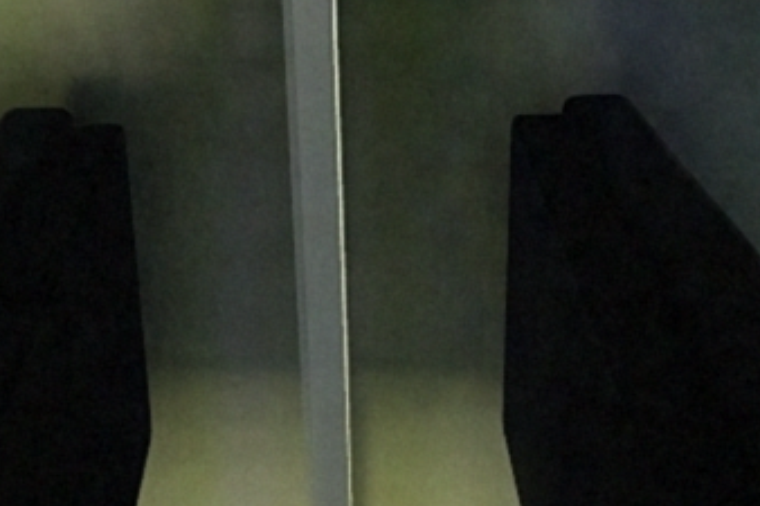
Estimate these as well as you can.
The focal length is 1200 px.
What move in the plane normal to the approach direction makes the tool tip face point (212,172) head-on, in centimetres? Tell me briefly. Move 0.8cm to the left and 0.2cm up.
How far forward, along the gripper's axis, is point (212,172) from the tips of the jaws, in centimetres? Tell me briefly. About 1.2cm along the axis.
